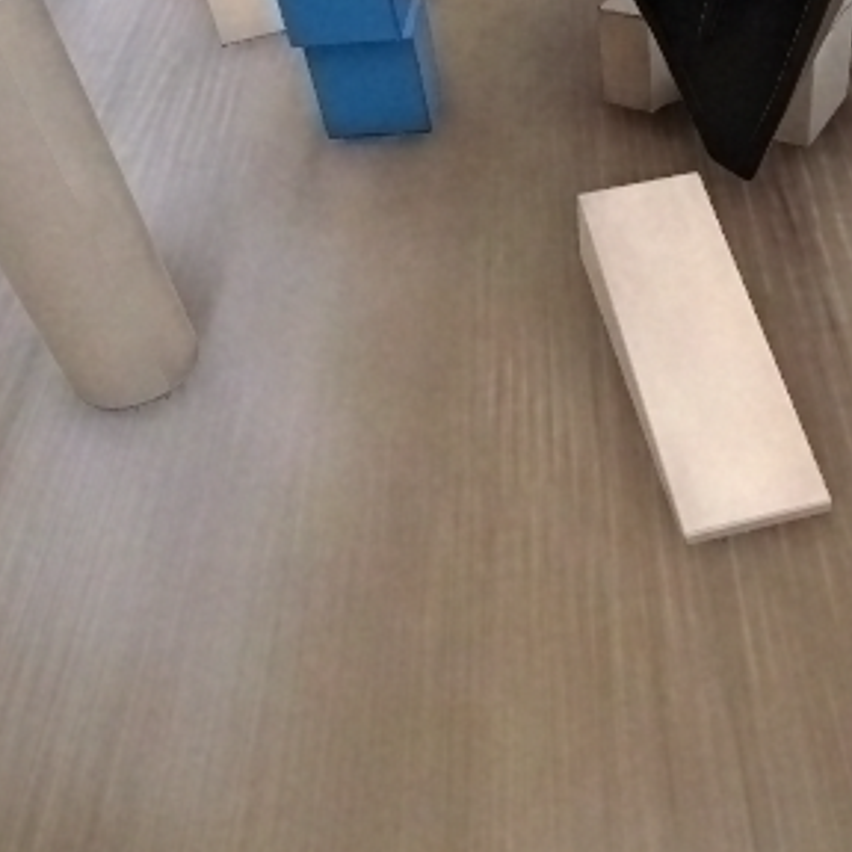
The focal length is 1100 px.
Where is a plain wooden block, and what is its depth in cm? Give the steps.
Position in the image: (708, 409)
Edge pixels: (624, 381), (762, 332)
Size in the image = √((762 - 624)² + (381 - 332)²) = 146 px
Real size ≈ 3.0 cm
Distance from the camera = focal length · real size / size in the image = 1100 · 3.0 / 146 = 22.6 cm
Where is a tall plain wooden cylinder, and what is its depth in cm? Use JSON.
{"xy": [25, 155], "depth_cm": 19.7}
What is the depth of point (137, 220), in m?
0.224
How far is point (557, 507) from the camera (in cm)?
21.4
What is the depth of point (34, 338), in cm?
26.3
